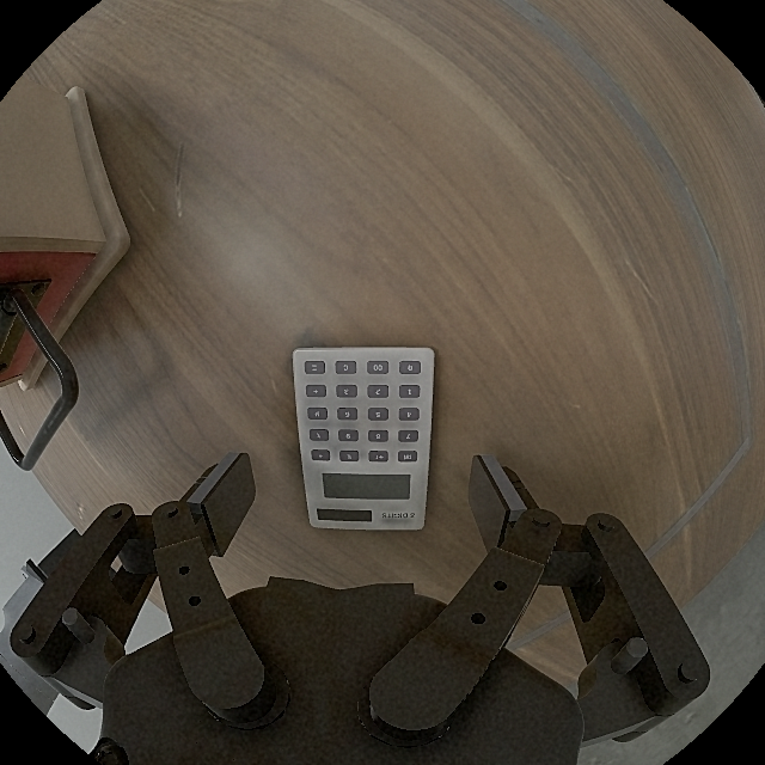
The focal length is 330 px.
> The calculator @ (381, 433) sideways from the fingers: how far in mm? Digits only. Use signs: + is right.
9
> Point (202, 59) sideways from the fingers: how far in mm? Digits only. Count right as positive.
-82
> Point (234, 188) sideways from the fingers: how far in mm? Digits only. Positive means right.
-53
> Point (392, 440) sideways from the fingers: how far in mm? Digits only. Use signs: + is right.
13
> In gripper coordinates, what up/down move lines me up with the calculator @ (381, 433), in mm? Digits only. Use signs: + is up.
12
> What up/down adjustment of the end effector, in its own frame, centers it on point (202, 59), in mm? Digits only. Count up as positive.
201
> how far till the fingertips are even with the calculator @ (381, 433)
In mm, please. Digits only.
8
